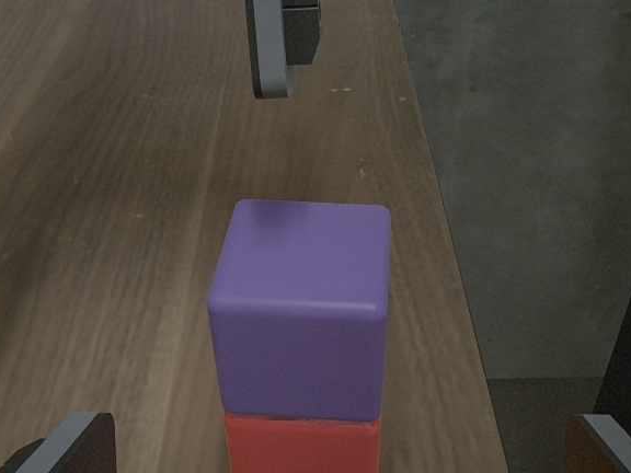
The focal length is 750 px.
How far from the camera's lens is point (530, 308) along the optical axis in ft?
4.146

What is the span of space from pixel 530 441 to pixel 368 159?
1.039 m

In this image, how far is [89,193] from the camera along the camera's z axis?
0.350 metres

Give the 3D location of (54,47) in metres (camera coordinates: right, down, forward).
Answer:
(-0.163, -0.118, 0.475)

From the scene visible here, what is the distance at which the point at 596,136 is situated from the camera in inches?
41.73

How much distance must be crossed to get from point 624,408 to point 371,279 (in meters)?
0.614

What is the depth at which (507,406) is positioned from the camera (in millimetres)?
1329

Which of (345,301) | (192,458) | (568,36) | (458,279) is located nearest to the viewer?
(345,301)

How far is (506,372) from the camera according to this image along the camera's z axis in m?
1.362

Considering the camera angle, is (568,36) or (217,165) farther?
(568,36)

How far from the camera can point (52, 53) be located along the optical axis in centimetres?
46.9

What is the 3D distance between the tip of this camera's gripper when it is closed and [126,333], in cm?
15.1

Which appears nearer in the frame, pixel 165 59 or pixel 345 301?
pixel 345 301

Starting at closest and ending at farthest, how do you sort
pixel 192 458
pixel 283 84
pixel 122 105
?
pixel 283 84 → pixel 192 458 → pixel 122 105

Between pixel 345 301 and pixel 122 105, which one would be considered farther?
pixel 122 105

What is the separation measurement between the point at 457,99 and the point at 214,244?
0.770m

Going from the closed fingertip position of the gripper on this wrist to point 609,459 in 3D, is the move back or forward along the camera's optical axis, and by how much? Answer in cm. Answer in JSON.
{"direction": "back", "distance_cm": 3.1}

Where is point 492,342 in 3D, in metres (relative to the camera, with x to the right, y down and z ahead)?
(0.311, 0.186, 1.314)

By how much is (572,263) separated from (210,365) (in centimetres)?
104.0

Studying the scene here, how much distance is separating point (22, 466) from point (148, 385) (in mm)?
144

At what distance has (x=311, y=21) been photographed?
14.7 centimetres

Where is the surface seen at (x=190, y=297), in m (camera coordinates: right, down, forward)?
(-0.049, 0.024, 0.294)

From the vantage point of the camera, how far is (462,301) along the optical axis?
28.9 cm

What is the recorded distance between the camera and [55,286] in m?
0.301

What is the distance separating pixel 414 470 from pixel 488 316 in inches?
42.53

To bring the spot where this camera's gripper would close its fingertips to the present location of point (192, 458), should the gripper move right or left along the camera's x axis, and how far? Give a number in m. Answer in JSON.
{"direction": "left", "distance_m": 0.043}

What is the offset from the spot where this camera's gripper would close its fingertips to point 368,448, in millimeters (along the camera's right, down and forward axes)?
(9, 14, 49)
